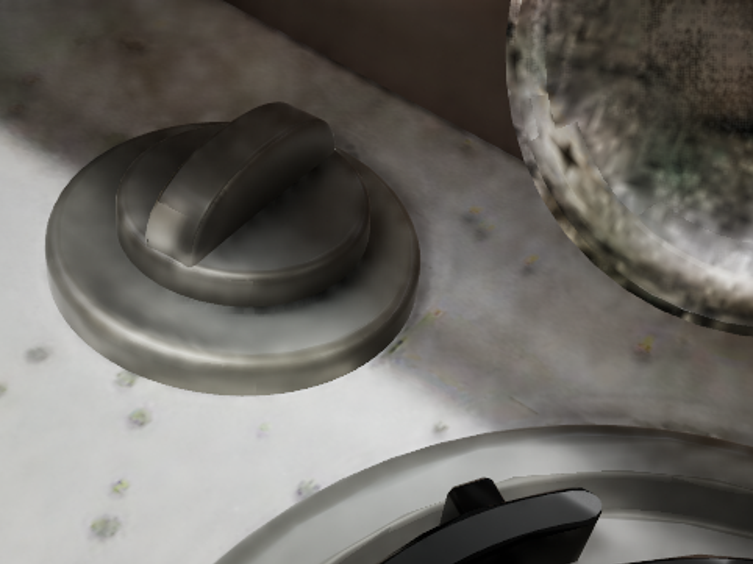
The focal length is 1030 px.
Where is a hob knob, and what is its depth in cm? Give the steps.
Pixel: (258, 228)
Edges: (126, 255), (360, 175)
Span in pixels = √((360 - 126)² + (255 - 175)²) = 247 px
True span ≈ 3.5 cm
Depth = focal length × true span / span in pixels = 1030 × 3.5 / 247 = 14.6 cm
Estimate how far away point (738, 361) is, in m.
0.16
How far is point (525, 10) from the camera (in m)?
0.08
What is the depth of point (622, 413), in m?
0.14
